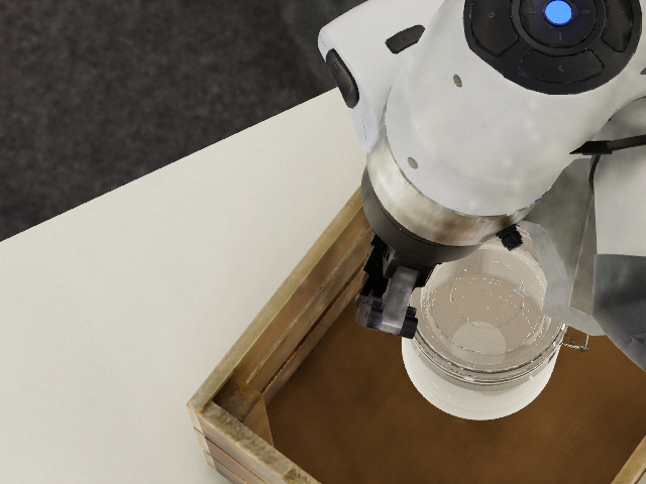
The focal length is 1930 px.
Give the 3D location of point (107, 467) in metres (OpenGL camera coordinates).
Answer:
(-0.132, -0.138, -1.182)

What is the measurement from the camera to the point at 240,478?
3.731 ft

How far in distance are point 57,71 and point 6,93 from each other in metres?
0.059

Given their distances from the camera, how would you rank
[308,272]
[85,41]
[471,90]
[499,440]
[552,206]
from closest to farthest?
[471,90]
[552,206]
[308,272]
[499,440]
[85,41]

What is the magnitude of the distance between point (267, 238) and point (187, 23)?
905mm

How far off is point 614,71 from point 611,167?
0.233 feet

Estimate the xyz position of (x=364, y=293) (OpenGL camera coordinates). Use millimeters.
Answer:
(23, -28, -1055)

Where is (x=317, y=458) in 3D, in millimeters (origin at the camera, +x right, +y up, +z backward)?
(-3, -132, -1174)

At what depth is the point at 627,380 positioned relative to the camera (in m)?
1.186

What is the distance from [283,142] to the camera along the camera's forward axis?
4.110 feet

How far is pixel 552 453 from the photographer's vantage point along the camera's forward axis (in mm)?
1172

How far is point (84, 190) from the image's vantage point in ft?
6.672

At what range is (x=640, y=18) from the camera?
78.2cm

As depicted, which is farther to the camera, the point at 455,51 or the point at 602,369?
the point at 602,369

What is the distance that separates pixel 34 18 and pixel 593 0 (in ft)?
4.584

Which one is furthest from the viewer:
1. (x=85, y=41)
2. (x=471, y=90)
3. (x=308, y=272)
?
(x=85, y=41)

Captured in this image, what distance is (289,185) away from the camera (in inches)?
48.92

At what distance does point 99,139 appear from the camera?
2.053m

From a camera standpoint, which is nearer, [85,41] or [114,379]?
[114,379]

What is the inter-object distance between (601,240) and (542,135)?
67 millimetres

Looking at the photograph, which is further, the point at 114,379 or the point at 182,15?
the point at 182,15

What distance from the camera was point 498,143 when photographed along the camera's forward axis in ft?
2.653

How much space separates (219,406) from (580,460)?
0.247 metres
